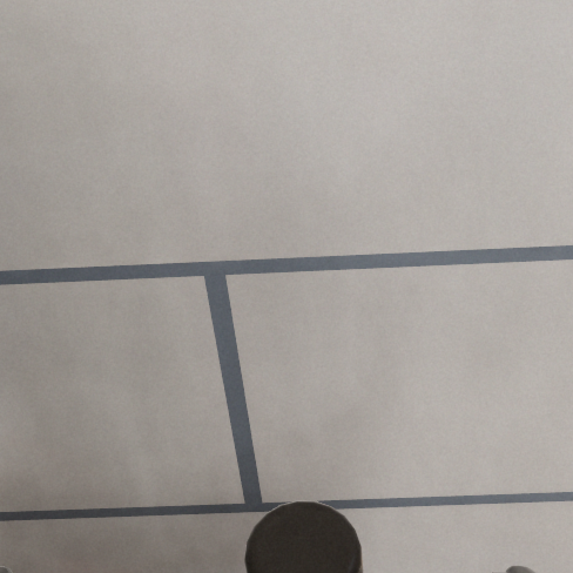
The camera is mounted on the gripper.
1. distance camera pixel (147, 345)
approx. 0.12 metres
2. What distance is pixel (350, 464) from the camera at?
approx. 0.14 metres
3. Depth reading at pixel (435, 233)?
approx. 0.11 metres
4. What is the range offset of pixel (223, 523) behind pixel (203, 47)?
approx. 0.05 metres
